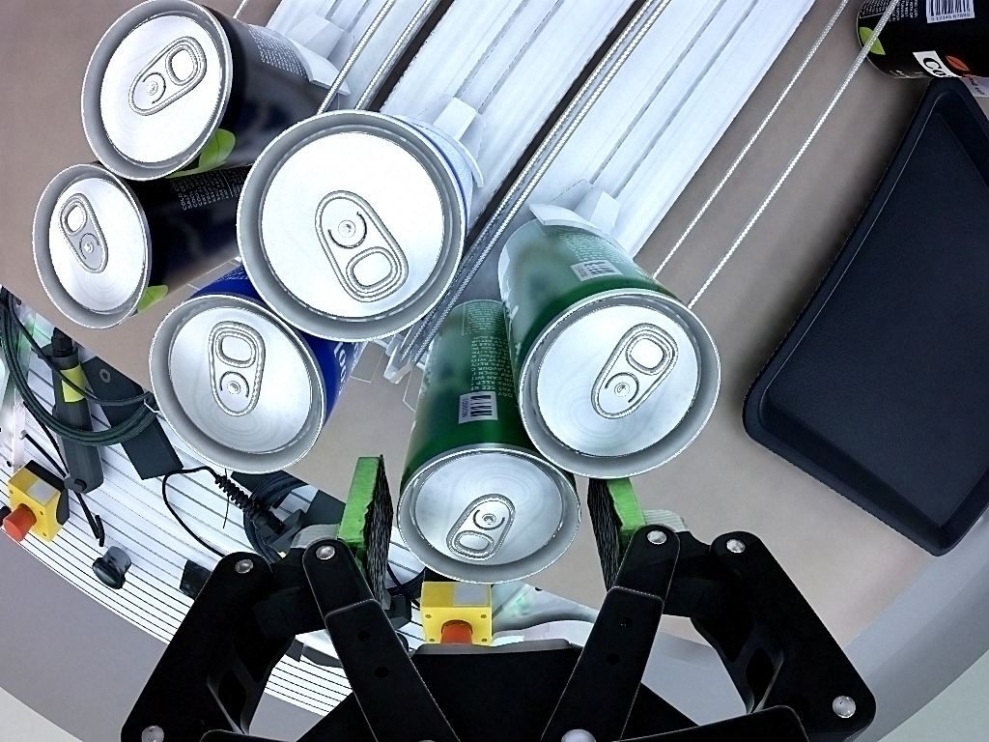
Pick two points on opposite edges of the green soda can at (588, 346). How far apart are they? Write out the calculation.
Real span ~ 5.0 cm
Edges: (511, 358), (708, 329)
Apparent span = sqrt((708 - 511)**2 + (358 - 329)**2) = 199 px
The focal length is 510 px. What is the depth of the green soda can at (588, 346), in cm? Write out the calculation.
Distance = focal length * real span / apparent span = 510 * 5.0 / 199 = 12.8 cm
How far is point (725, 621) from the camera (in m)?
0.110
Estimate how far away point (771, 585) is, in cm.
9.3
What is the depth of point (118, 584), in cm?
51.4
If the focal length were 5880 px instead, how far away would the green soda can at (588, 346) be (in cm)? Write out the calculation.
Distance = focal length * real span / apparent span = 5880 * 5.0 / 199 = 147.7 cm
